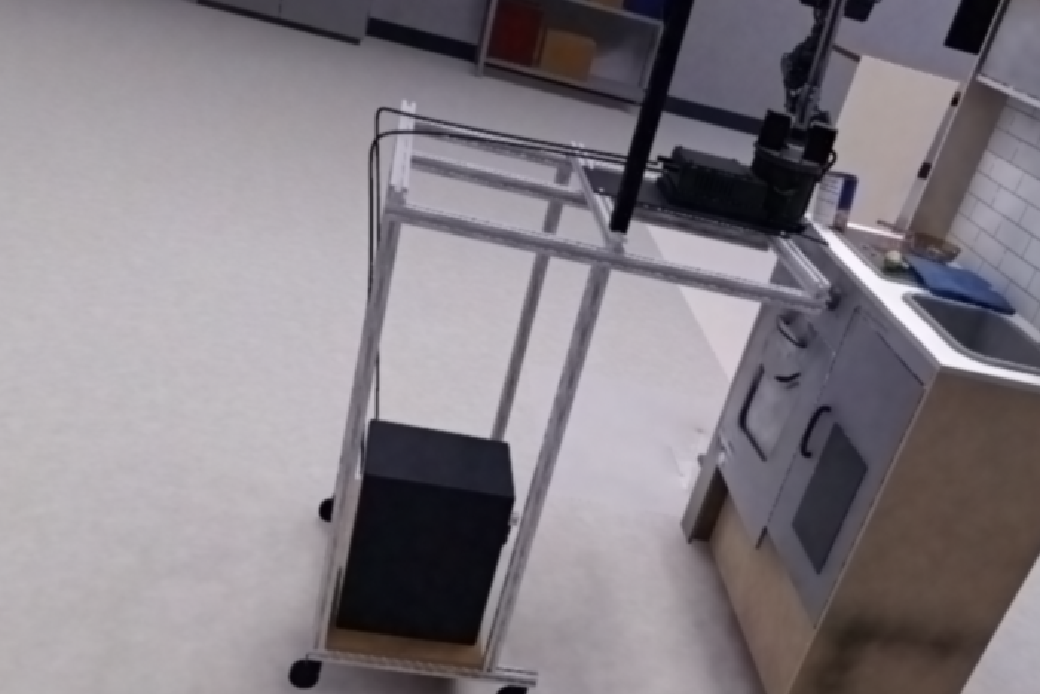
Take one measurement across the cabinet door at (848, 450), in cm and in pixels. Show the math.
Real size ≈ 39.4 cm
Edge pixels: (793, 585), (891, 347)
Size in pixels = √((891 − 793)² + (585 − 347)²) = 257 px
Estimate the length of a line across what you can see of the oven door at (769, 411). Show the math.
Real size ≈ 29.8 cm
Edge pixels: (747, 473), (805, 316)
Size in pixels = √((805 − 747)² + (473 − 316)²) = 167 px
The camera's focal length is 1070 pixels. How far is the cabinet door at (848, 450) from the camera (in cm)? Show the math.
Distance from the camera = focal length × real size ÷ size in pixels = 1070 × 39.4 ÷ 257 = 164.0 cm
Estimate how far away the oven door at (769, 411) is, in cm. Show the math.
Distance from the camera = focal length × real size ÷ size in pixels = 1070 × 29.8 ÷ 167 = 190.9 cm
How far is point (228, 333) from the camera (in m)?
2.435
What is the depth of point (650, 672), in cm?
176.9
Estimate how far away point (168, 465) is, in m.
1.919
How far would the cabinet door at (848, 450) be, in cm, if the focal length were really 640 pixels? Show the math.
Distance from the camera = focal length × real size ÷ size in pixels = 640 × 39.4 ÷ 257 = 98.1 cm
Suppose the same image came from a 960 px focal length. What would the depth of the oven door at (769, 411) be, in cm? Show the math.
Distance from the camera = focal length × real size ÷ size in pixels = 960 × 29.8 ÷ 167 = 171.3 cm
